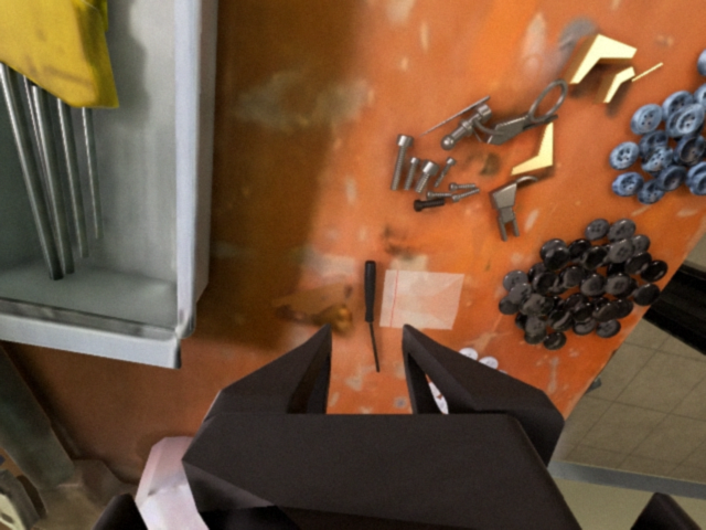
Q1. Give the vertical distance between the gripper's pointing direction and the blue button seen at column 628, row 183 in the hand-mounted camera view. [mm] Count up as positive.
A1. 68

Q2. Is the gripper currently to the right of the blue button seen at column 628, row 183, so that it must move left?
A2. No

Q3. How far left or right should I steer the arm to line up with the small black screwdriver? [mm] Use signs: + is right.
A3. 3

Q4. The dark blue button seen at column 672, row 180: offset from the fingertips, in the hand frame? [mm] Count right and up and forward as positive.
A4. 167, 70, 42

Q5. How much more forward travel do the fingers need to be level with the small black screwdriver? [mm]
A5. 39

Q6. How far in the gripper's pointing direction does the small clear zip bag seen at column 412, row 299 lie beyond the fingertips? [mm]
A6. 39

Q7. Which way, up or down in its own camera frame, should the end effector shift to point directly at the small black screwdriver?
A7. up

